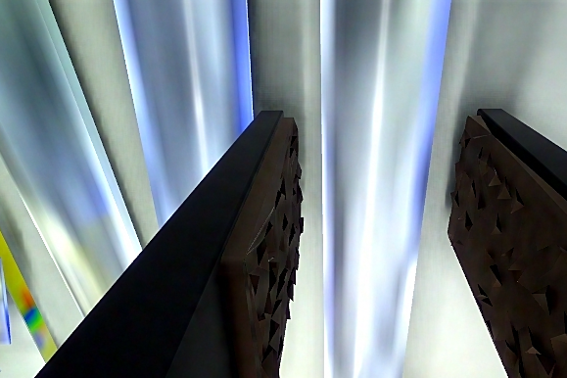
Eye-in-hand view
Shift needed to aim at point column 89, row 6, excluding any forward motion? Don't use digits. Fifty-one millimetres left and twenty-nine millimetres up.
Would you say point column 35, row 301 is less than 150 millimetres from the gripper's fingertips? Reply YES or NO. YES.
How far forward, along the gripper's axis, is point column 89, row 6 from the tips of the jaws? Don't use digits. Seven millimetres.
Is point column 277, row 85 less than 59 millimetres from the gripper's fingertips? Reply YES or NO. YES.
